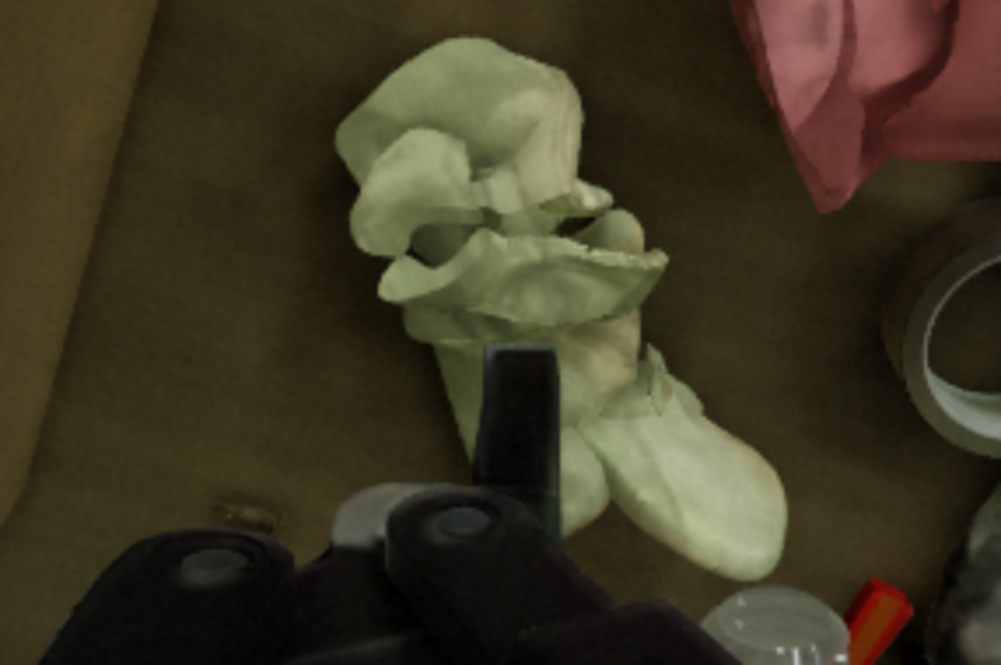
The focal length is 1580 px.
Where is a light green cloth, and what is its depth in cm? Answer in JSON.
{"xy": [460, 159], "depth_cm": 55.4}
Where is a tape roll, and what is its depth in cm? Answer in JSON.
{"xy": [985, 229], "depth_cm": 58.5}
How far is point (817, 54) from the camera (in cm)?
50.2
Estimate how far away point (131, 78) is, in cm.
58.5
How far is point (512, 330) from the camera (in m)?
0.593
